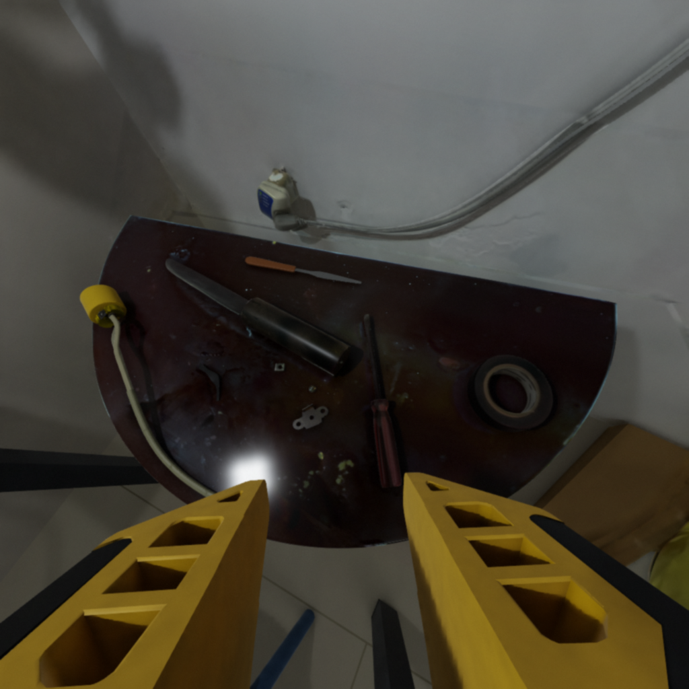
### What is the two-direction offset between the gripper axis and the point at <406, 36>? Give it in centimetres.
right: 7.7 and up: 26.2

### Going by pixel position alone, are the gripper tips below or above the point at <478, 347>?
below

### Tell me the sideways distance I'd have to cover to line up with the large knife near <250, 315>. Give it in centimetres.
left: 7.7

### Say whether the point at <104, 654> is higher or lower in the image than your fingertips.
lower

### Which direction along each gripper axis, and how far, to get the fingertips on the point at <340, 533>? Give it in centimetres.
right: 0.4, down: 14.3 and forward: 9.5

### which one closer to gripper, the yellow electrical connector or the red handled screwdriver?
red handled screwdriver

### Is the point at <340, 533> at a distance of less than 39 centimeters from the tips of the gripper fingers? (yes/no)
yes

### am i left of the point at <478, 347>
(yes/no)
yes

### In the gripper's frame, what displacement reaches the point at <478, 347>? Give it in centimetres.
right: 13.7, down: 2.6 and forward: 18.7

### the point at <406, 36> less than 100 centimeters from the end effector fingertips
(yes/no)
yes

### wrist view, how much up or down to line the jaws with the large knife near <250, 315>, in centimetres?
up: 0.3

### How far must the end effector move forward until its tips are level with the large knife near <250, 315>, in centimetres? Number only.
20.2

